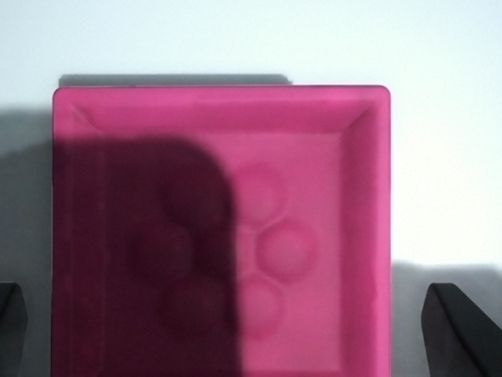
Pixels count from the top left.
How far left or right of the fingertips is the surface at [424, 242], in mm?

From here, 49 millimeters to the right.

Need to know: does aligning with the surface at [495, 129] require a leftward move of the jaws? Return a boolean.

False

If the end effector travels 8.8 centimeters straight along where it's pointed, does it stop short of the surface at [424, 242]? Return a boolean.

False

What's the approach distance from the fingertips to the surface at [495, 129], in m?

I'd say 0.052 meters.

